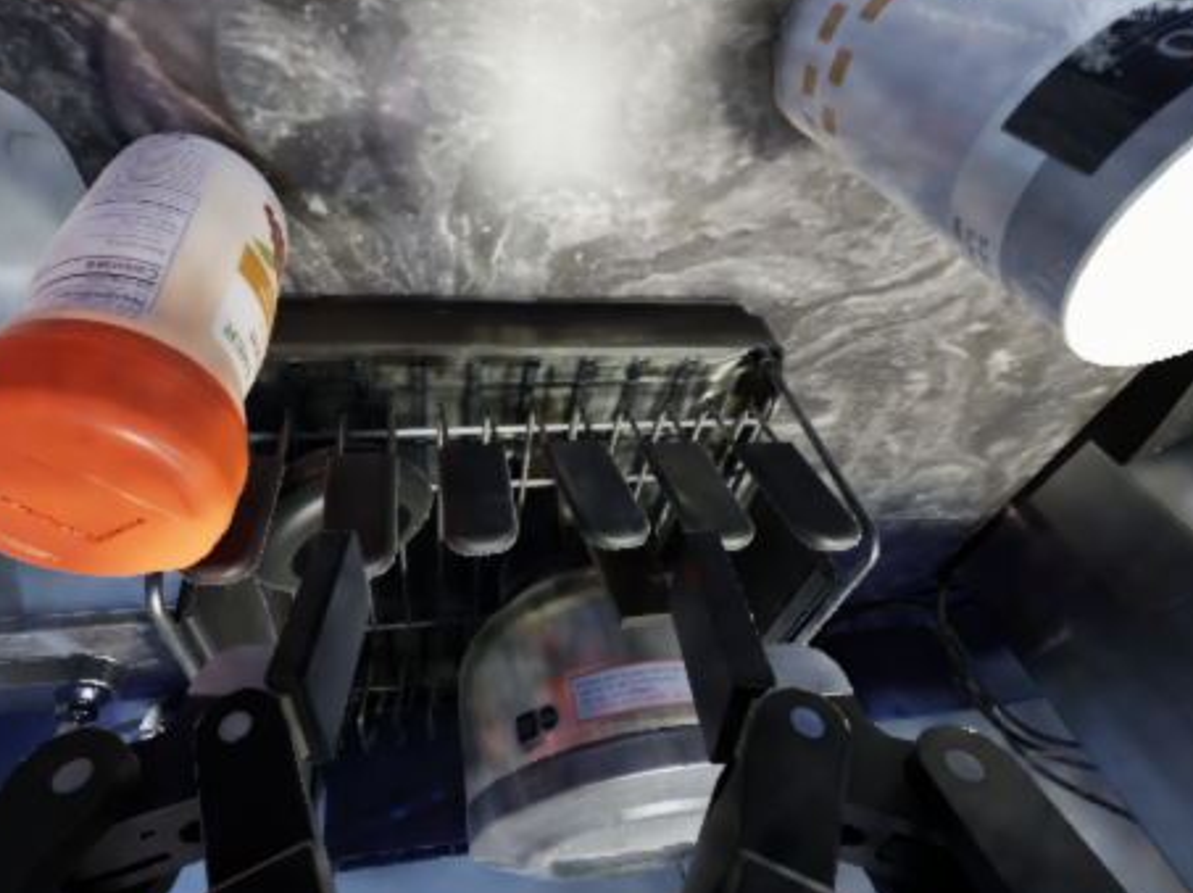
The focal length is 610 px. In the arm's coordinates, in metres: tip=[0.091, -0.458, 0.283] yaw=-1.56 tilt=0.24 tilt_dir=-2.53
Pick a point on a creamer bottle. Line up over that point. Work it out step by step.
Creamer bottle: at (206, 288)
Where the gripper would land: (451, 162)
Error right in the picture: about -0.084 m
Error up in the picture: about 0.005 m (measured in the arm's xy plane; from this camera angle, the point appears below the landing spot)
Picture right, in the arm's axes = (cos(yaw), sin(yaw)) = (cos(-1.56), sin(-1.56)) = (0.011, -1.000)
Picture up, in the arm's axes = (-sin(yaw), cos(yaw)) = (1.000, 0.011)
Move = error right * picture right + error up * picture up = -0.084 * (0.011, -1.000) + 0.005 * (1.000, 0.011) = (0.004, 0.084) m
New position = tip + move = (0.091, -0.458) + (0.004, 0.084) = (0.095, -0.374) m
Length of the move = sqrt(0.004^2 + 0.084^2) = 0.084 m
Lined up before the move (within 0.02 m)? 0.084 >= 0.02, so no
